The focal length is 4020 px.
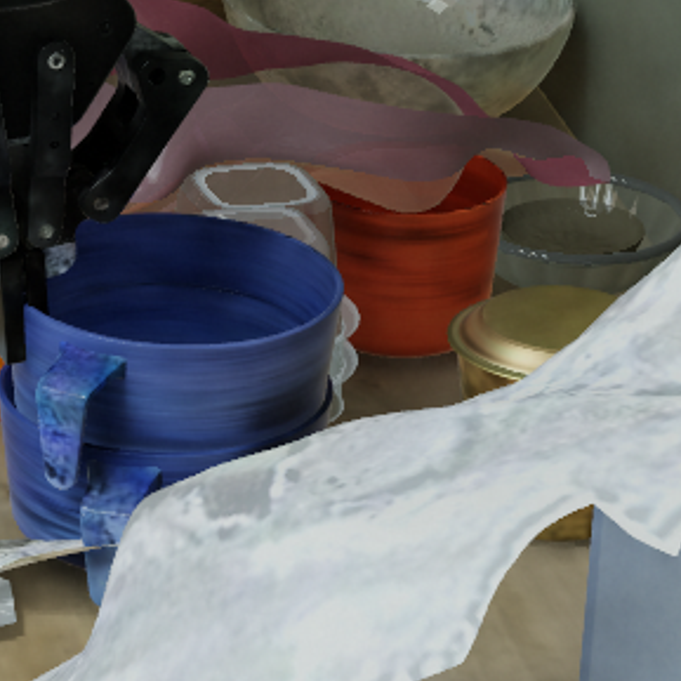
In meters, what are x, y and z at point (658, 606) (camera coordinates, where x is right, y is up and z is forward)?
(0.086, -0.072, 1.084)

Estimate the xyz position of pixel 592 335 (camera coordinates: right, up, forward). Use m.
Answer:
(0.069, 0.001, 1.095)

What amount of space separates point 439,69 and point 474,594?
2.025ft

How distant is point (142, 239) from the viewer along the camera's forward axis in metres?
1.332

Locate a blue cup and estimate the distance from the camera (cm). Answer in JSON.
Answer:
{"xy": [253, 326], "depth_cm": 133.4}

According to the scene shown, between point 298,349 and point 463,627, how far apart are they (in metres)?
0.273

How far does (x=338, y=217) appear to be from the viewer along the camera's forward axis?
1.423 meters

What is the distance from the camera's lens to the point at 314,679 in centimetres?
100.7

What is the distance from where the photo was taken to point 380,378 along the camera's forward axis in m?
1.433

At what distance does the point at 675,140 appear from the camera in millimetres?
1548

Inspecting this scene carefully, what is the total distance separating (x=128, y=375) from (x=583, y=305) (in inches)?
6.50

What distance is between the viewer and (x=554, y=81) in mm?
1700

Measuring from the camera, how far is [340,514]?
3.428 feet

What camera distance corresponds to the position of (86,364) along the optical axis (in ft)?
4.067
